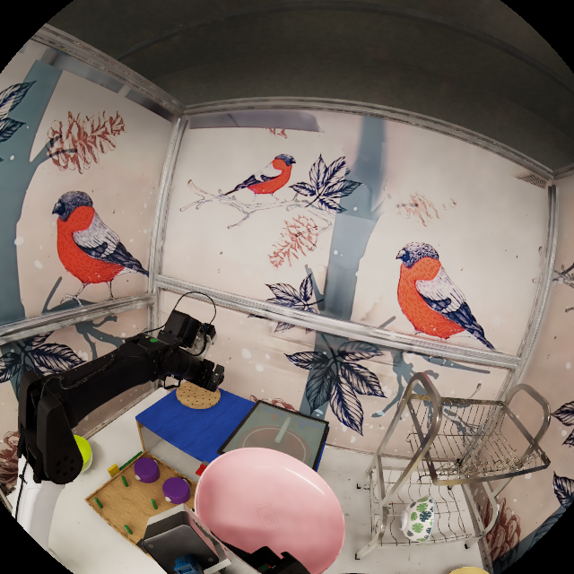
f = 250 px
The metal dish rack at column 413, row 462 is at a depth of 29.7 centimetres.
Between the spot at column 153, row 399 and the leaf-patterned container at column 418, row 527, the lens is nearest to the leaf-patterned container at column 418, row 527.
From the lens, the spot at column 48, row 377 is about 19.2 centimetres away.
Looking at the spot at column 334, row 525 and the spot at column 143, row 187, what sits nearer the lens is the spot at column 334, row 525.
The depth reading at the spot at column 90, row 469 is 35.4 centimetres.
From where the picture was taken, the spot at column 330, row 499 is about 25.2 centimetres away.
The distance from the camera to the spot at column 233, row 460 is 26.4 centimetres.
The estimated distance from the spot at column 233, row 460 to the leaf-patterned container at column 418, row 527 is 41.6 centimetres.
